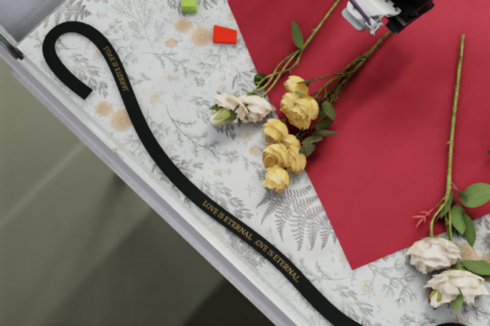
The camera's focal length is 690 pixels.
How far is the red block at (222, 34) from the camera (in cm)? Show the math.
Actual size ≈ 4.2 cm
Edge pixels: (213, 34), (236, 35)
Size in pixels = √((236 - 213)² + (35 - 34)²) = 23 px
Depth = focal length · actual size / size in pixels = 690 · 4.2 / 23 = 126.0 cm
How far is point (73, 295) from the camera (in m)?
1.850
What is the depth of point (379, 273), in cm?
106.6
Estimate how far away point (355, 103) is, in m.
1.162
